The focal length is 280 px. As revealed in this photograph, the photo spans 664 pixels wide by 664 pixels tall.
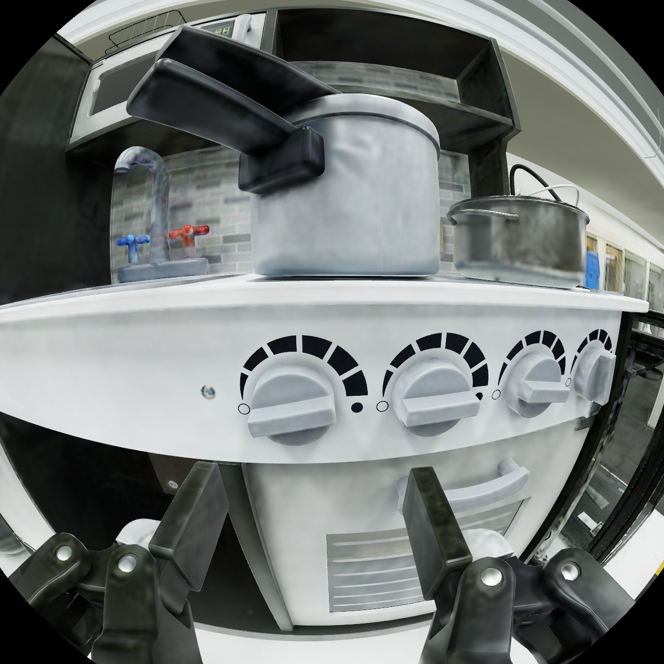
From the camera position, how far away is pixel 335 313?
0.127m

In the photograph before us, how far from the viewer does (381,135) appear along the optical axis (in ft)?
0.358

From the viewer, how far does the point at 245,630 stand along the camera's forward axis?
0.699 ft

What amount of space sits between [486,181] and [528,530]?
44.9 cm

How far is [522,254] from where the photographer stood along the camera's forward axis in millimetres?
141

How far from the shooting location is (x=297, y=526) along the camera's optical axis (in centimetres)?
16.9

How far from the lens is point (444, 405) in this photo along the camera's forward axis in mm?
117

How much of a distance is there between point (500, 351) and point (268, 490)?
165mm

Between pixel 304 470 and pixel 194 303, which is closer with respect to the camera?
pixel 194 303

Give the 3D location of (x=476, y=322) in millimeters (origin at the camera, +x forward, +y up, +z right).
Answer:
(132, 5, 75)

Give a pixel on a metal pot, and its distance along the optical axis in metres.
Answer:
[553,254], 0.132 metres

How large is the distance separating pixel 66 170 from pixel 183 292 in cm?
37.9

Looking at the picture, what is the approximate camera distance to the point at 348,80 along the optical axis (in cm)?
31.2

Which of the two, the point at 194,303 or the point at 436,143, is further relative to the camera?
the point at 436,143

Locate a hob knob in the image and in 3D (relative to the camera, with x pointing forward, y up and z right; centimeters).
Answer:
(278, 395), at (12.0, -2.8, -2.3)

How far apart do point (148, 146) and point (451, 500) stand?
509 millimetres

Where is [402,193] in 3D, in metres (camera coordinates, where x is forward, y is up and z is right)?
(0.117, 0.065, 0.033)

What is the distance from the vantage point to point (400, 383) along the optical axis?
0.131 meters

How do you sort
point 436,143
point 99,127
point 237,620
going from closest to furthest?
point 436,143 → point 99,127 → point 237,620
